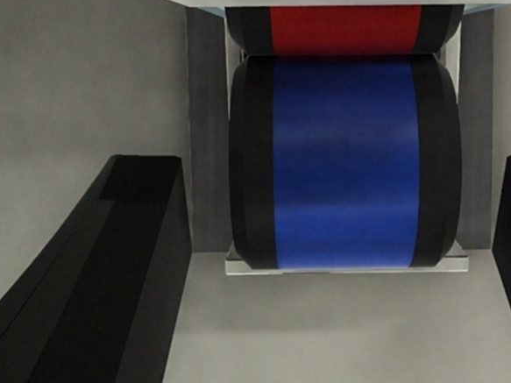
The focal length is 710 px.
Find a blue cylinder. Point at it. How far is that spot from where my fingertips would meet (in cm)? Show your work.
Where the fingertips would meet: pixel (343, 200), depth ≈ 12.2 cm
Blue cylinder: pixel (307, 187), depth ≈ 10.8 cm
Ahead = object depth − fingertip depth = 10.8 − 12.2 = -1.4 cm
Right of the fingertips ≈ -0.6 cm
Down from the fingertips ≈ -0.3 cm
Straight-line distance = √(ahead² + right² + down²) = √((-1.4)² + (-0.6)² + (-0.3)²) = 1.6 cm
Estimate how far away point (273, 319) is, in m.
0.16
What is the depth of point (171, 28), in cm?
15.7
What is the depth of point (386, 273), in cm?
16.3
